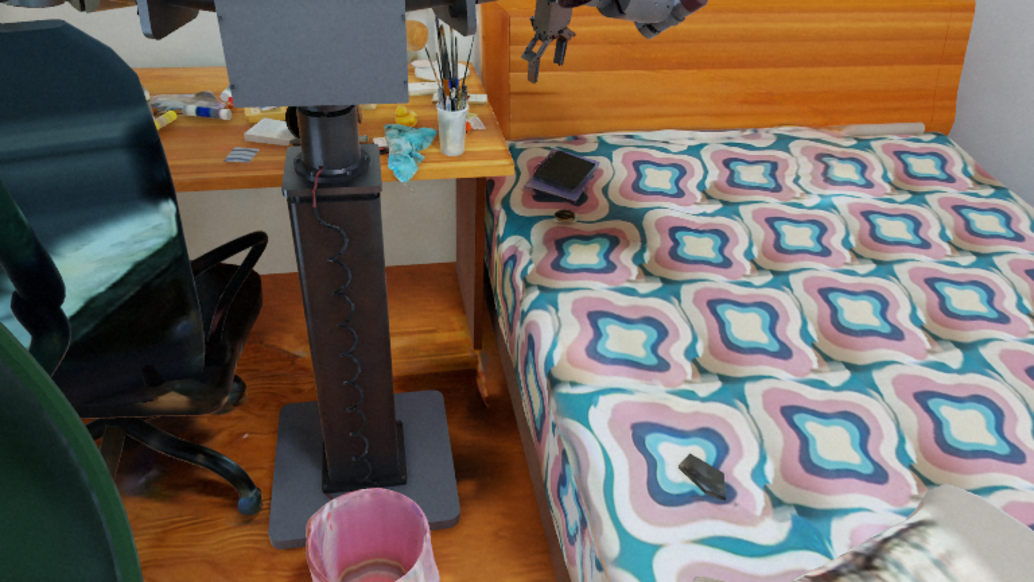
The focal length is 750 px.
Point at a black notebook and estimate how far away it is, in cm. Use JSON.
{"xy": [566, 174], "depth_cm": 200.6}
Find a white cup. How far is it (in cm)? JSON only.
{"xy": [451, 142], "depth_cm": 162.9}
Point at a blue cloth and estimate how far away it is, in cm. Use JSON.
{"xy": [401, 147], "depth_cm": 161.4}
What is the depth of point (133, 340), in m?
1.302
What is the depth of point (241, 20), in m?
1.098
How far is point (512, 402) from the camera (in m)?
2.018
